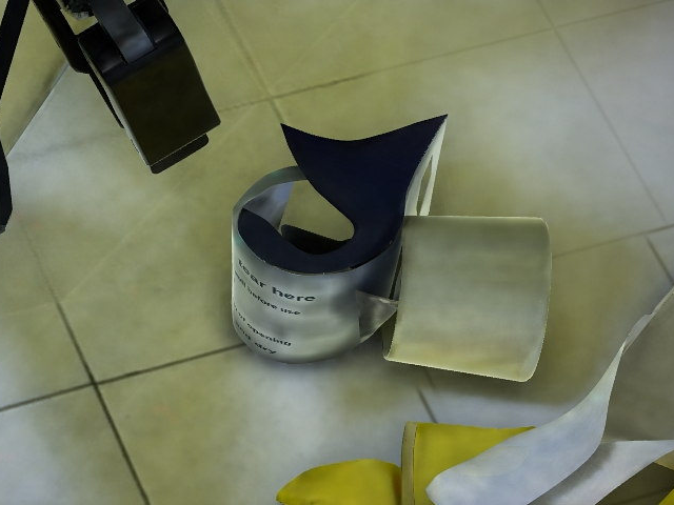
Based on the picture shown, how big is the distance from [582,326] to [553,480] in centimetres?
11.8

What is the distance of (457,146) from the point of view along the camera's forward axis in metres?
1.180

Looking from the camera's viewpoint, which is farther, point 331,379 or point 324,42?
point 324,42

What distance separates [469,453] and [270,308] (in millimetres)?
91

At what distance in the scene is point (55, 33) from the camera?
37.12 inches

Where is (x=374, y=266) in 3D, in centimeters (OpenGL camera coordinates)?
(1.3, -0.5, -107.5)

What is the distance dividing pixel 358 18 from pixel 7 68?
0.393 metres

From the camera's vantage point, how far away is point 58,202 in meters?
1.149

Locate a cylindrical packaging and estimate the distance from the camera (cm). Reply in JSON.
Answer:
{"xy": [282, 302], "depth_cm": 107.9}

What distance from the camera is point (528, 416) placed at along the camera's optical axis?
1101 millimetres

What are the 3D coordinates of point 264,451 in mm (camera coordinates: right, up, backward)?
(-25, -70, -1083)

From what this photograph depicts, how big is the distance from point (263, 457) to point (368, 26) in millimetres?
214

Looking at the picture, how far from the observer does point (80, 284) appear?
112.5cm

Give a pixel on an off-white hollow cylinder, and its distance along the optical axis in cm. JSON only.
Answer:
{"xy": [503, 291], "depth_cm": 106.9}

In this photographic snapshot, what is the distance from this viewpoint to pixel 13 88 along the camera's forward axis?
1.178m

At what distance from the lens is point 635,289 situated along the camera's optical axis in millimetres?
1141

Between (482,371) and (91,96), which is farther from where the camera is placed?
(91,96)

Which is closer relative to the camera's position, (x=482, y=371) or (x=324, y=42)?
(x=482, y=371)

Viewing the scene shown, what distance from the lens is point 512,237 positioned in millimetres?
1080
